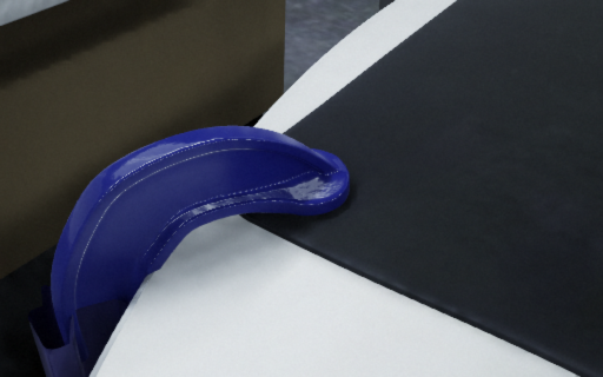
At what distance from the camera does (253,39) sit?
70.4 centimetres

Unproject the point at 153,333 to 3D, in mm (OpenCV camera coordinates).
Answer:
(-36, 36, 186)

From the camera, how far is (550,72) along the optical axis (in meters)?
0.296

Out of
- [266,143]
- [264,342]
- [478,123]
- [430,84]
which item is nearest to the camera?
[264,342]

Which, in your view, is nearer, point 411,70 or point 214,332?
point 214,332

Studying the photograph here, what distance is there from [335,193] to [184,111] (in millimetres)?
460

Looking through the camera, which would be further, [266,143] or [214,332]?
[266,143]

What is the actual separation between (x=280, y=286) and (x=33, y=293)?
85.1 centimetres

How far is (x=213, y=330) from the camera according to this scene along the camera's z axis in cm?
18.8

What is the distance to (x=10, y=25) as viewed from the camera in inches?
19.10

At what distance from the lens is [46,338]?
214mm

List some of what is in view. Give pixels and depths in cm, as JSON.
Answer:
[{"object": "blue clamp", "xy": [258, 178], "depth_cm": 21.6}]

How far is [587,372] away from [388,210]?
7.2 centimetres

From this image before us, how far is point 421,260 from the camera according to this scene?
0.207 m

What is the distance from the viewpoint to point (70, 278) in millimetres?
192

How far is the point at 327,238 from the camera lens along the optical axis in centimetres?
21.3

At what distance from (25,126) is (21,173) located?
3.6 cm

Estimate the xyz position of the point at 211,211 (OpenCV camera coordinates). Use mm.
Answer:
(-25, 6, 206)
